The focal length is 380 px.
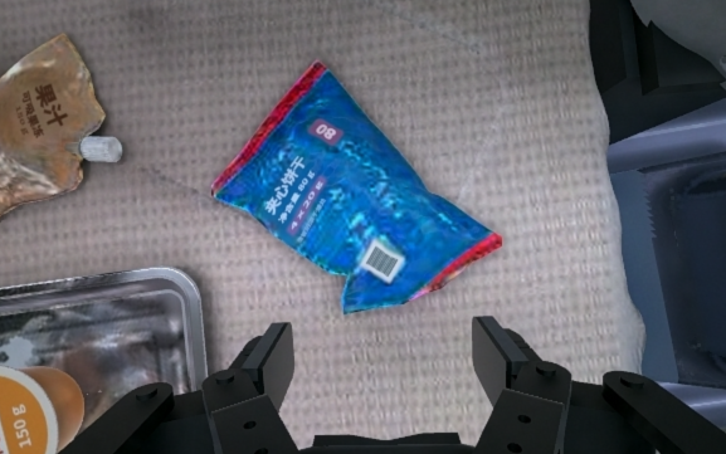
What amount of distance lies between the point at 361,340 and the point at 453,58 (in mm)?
226

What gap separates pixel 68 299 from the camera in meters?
0.290

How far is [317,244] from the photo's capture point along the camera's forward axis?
27.4 cm

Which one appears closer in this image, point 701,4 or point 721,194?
point 701,4

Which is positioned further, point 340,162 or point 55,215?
point 55,215

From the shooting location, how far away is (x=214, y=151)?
295 mm

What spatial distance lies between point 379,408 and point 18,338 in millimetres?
285

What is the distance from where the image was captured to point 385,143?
27.8cm

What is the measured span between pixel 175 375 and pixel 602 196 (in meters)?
0.348

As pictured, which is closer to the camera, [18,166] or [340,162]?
[340,162]

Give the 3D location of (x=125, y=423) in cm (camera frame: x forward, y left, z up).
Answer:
(8.7, 5.4, -4.5)

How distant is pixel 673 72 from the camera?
26.7cm

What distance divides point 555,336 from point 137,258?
32.2 centimetres

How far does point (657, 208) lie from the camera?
1.401 feet

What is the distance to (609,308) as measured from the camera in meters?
0.278

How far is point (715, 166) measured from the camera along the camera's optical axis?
0.390 metres

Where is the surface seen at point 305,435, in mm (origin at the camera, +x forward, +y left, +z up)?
(285, 43, -156)
